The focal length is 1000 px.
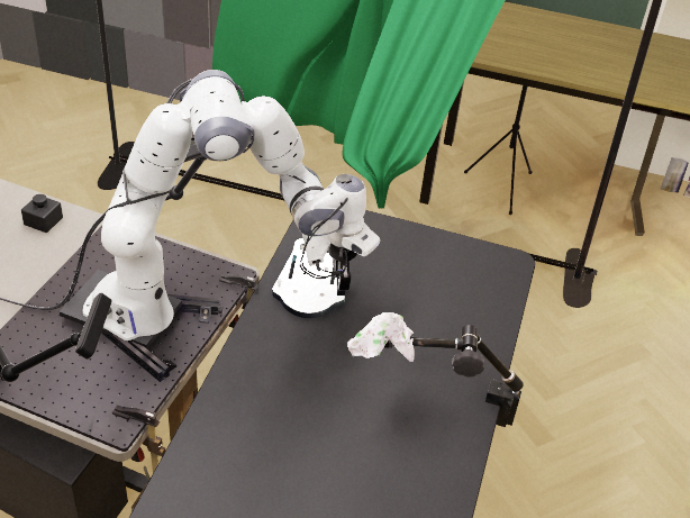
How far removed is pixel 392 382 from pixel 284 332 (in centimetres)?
30.7

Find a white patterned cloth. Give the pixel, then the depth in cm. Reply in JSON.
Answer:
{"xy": [377, 327], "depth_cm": 216.5}

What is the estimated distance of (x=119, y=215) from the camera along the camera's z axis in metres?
2.148

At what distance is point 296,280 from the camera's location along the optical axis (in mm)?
2622

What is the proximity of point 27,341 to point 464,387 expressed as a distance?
42.20 inches

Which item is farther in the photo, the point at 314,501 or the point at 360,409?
the point at 360,409

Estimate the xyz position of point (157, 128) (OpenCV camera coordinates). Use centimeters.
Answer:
(-38.2, -26.6, 203.2)

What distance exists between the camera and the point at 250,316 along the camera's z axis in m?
2.544

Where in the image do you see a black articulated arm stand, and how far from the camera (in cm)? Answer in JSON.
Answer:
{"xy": [507, 391], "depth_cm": 237.0}

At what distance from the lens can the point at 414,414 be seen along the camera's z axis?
2.347 metres

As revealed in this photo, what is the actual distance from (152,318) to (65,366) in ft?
0.767

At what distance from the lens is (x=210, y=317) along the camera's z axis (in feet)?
8.294

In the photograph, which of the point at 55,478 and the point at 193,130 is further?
the point at 55,478

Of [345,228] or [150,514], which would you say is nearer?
[150,514]

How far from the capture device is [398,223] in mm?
2853

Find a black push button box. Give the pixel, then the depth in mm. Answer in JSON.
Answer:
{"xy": [36, 217], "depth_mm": 2709}

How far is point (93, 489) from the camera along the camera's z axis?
2694 mm

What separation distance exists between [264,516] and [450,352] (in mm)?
658

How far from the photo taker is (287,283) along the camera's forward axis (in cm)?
261.0

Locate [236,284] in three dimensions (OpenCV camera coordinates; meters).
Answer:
(-0.286, 0.068, 2.622)
